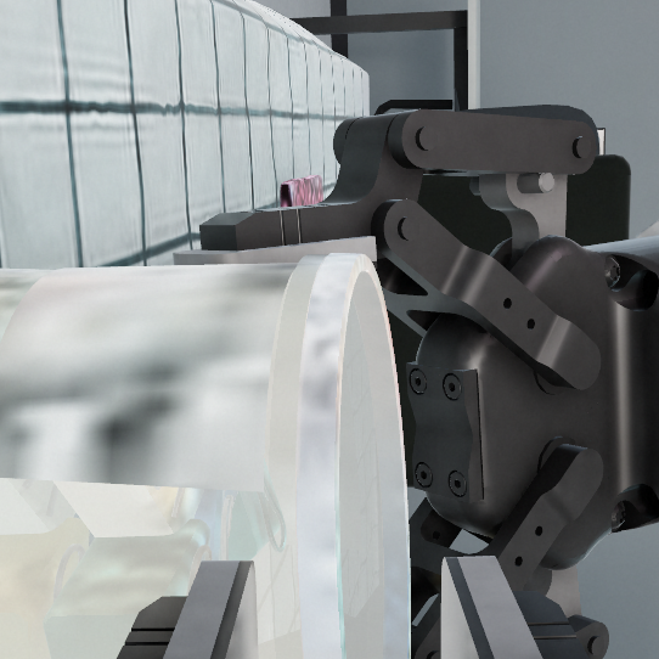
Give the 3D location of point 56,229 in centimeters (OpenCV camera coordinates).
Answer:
(-6.0, -2.2, 25.6)

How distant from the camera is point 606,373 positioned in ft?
0.941

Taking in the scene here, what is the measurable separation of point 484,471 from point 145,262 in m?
0.113

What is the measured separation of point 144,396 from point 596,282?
0.148 m

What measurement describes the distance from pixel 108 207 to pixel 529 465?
12.1cm

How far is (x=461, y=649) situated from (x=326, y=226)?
0.400ft

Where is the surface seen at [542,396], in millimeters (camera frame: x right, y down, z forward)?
(51, 16, 274)

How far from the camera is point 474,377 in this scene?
0.262m

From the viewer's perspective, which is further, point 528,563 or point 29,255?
point 528,563

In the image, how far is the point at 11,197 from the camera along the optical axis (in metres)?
0.233

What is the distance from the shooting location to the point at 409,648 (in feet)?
0.783

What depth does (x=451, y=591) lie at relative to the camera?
0.142 m

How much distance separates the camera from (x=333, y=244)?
235 mm

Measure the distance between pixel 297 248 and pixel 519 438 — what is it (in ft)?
0.254

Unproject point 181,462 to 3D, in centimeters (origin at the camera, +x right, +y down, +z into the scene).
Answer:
(-2.1, 1.9, 16.1)

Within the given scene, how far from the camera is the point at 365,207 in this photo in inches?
9.61

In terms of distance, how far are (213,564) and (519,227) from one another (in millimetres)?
159

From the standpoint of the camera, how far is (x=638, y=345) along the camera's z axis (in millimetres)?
286

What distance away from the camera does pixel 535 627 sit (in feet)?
0.444
